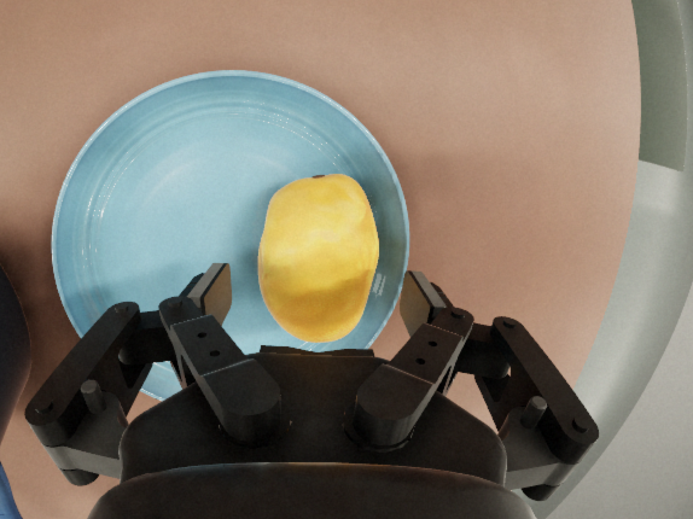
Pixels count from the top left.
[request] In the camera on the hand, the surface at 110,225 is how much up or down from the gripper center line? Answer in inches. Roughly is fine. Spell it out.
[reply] One inch up.
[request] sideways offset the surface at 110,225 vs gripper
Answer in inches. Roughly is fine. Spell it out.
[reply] Five inches to the left.
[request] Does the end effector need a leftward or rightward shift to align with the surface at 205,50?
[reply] Left.
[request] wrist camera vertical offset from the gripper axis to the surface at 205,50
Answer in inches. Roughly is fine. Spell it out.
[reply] Five inches up.
